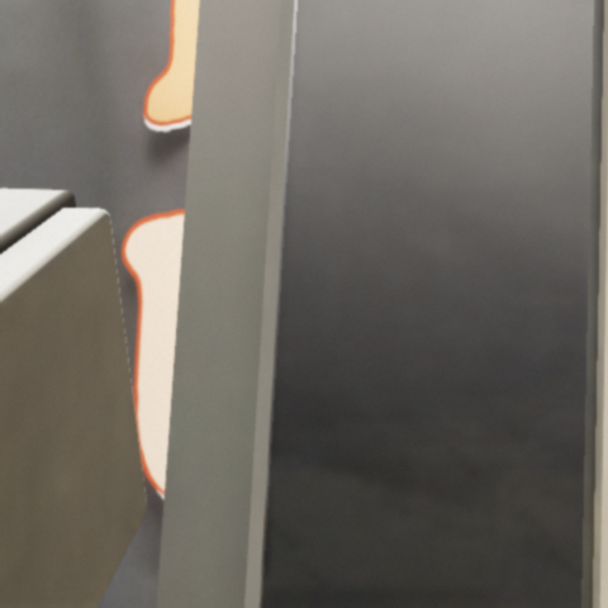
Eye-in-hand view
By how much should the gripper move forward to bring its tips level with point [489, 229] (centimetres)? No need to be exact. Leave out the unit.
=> 1
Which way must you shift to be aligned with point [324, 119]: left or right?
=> left
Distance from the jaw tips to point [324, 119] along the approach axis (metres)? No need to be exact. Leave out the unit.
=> 0.02
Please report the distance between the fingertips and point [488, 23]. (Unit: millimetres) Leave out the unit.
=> 32
